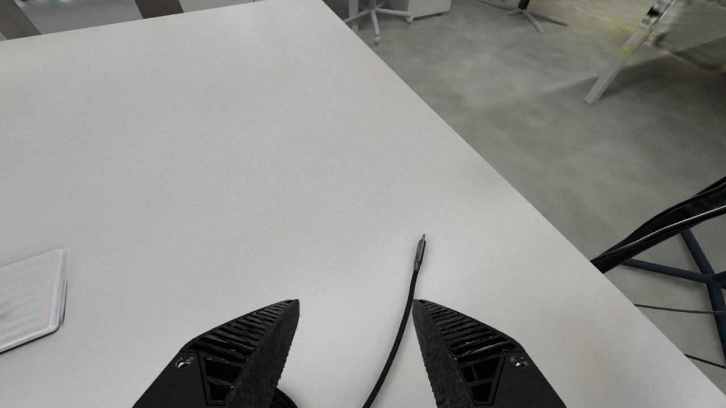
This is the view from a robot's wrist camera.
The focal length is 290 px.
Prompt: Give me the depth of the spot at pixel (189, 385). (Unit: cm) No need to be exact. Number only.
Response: 8

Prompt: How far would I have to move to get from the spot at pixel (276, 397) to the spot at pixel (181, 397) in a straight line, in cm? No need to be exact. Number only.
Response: 15

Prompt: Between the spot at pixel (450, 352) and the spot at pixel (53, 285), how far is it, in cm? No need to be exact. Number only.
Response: 34

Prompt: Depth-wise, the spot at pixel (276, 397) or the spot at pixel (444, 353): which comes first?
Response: spot at pixel (444, 353)

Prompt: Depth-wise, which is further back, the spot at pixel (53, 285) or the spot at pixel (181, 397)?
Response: spot at pixel (53, 285)

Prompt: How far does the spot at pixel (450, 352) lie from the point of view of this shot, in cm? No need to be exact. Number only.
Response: 9

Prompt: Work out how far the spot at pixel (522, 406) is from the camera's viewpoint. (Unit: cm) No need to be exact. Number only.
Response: 7

